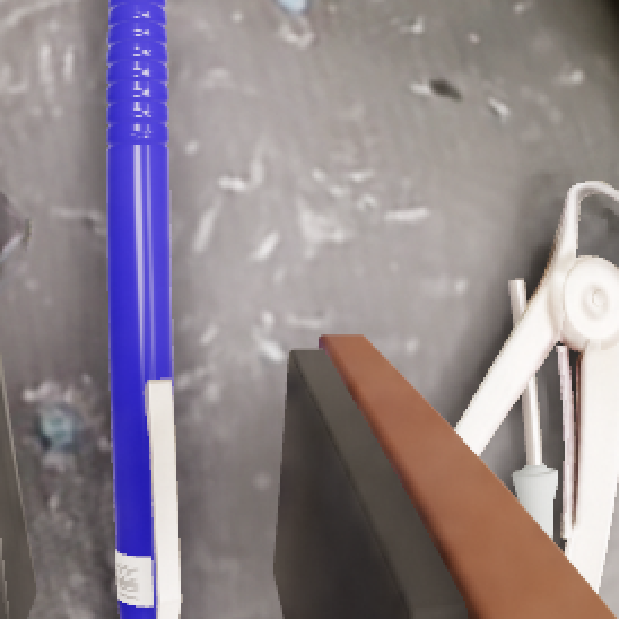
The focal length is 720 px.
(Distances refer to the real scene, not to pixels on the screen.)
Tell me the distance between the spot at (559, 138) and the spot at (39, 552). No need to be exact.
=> about 10 centimetres
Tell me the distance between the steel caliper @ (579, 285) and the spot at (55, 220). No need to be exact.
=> about 7 centimetres
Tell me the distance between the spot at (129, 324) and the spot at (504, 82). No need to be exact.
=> about 7 centimetres
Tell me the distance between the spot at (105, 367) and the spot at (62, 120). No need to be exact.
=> about 3 centimetres
